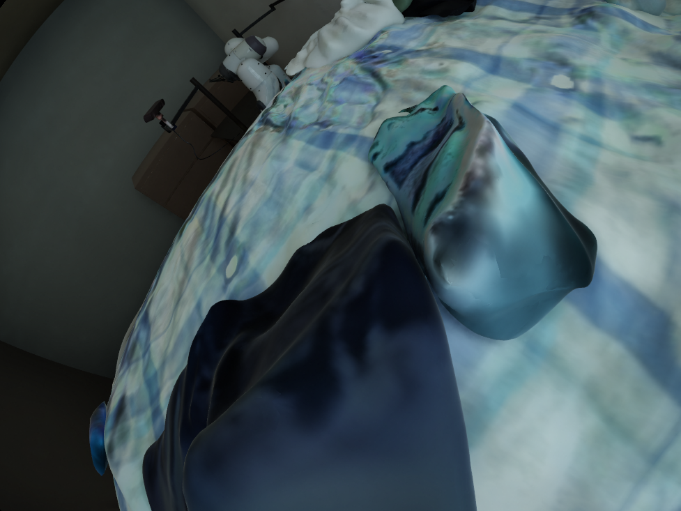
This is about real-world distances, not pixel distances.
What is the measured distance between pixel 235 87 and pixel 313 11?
102.6 cm

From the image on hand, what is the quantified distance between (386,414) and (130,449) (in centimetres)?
58.4

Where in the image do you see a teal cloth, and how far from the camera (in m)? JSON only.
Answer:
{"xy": [468, 256], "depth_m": 0.148}

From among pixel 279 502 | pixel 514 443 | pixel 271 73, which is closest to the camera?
pixel 279 502

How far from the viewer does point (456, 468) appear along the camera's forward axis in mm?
106

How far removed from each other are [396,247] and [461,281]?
0.042 m

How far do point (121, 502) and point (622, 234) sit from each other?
94.2 centimetres

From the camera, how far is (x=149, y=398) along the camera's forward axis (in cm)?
43.9

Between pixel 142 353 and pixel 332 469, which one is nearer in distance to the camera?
pixel 332 469

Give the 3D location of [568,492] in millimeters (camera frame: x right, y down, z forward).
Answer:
(193, 201, 135)

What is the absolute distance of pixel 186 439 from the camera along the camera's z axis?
23.7 centimetres

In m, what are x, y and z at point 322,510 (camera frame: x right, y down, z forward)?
(-0.008, 0.112, 0.094)

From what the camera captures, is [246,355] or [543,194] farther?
[246,355]

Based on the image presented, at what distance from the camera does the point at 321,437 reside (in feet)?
0.362

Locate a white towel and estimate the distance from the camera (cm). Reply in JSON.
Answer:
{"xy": [364, 16], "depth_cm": 56.2}

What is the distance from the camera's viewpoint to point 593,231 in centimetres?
18.3

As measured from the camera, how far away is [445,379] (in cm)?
12.4

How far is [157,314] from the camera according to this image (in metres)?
0.548

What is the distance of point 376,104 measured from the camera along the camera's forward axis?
0.475 m
